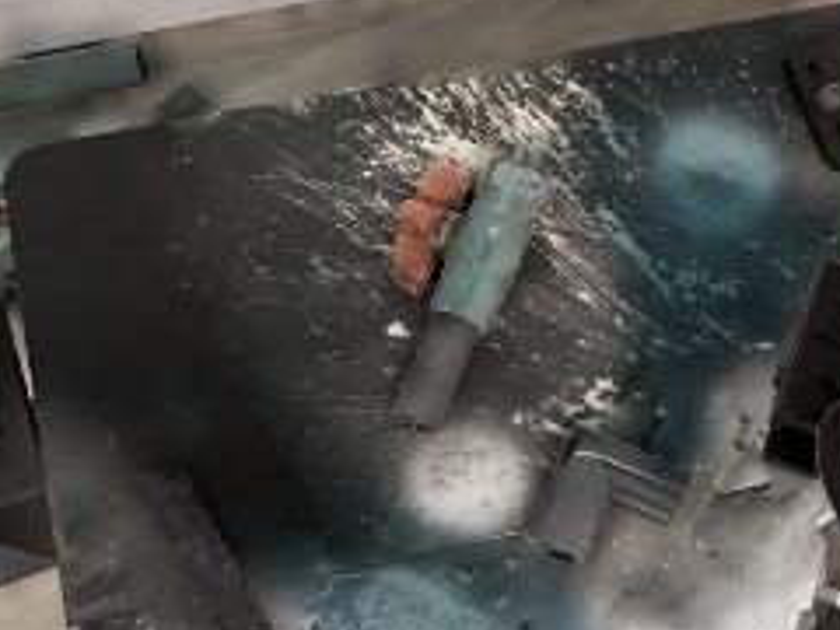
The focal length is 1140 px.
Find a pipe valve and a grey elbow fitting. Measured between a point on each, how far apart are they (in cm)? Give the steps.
Pipe valve: at (523, 183), depth: about 52.3 cm
Grey elbow fitting: at (607, 474), depth: about 50.0 cm
Difference in the image plane: about 13.8 cm
Depth difference = 52.3 - 50.0 = 2.3 cm
Distance = sqrt(difference in the image plane^2 + depth difference^2) = sqrt(13.8^2 + 2.3^2) = 14.0 cm
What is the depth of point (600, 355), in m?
0.54
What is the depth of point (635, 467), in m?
0.50
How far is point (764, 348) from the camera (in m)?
0.54
